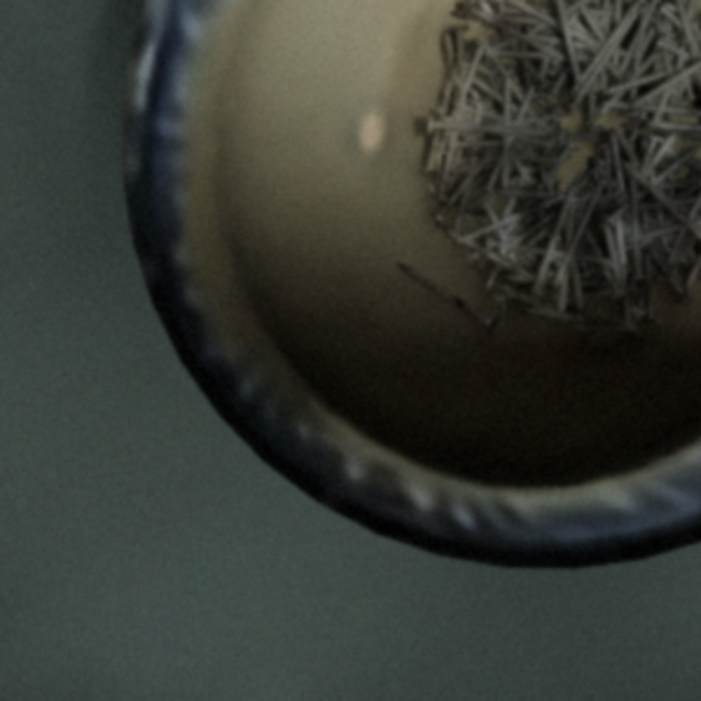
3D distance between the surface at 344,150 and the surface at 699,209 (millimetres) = 45
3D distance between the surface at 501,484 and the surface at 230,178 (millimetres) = 52
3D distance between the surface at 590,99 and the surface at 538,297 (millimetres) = 25
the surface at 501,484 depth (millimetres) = 271
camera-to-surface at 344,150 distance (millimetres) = 275
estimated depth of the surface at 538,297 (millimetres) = 269
